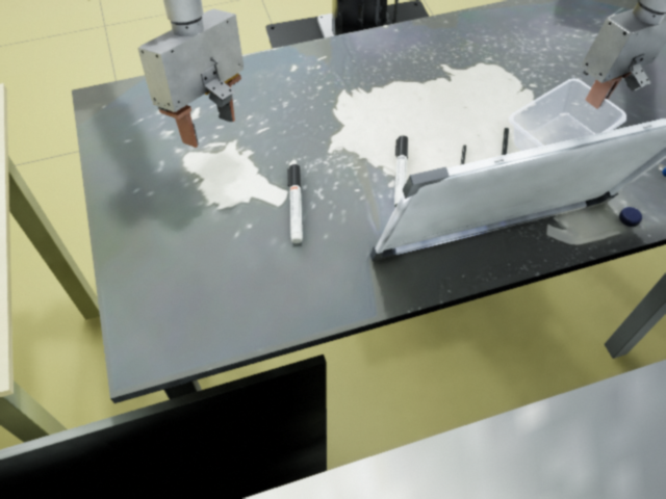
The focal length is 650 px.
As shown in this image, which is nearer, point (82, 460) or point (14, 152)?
point (82, 460)

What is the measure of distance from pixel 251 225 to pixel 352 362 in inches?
30.59

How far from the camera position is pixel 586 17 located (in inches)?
51.29

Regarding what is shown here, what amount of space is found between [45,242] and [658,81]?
1.309 m

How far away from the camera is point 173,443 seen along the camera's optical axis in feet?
3.521

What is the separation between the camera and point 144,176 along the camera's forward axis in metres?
1.072

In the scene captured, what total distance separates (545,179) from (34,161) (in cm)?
173.6

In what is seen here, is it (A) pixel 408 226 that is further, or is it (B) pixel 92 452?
(B) pixel 92 452

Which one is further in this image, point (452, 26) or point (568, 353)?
point (568, 353)

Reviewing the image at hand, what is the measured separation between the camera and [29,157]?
2.071 m

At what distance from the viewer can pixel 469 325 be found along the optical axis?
1758mm

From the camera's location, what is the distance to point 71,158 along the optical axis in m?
2.070

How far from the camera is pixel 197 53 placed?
863 millimetres

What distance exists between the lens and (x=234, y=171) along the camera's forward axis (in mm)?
1080

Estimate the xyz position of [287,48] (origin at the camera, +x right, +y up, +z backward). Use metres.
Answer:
(-0.087, 0.388, -1.246)

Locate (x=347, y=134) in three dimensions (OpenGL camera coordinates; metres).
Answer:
(0.024, 0.200, -1.126)

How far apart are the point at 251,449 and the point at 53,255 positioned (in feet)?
2.188

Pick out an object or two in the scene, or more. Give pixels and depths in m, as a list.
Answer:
- small whiteboard [559,179]: 0.871 m
- white marker [296,201]: 1.023 m
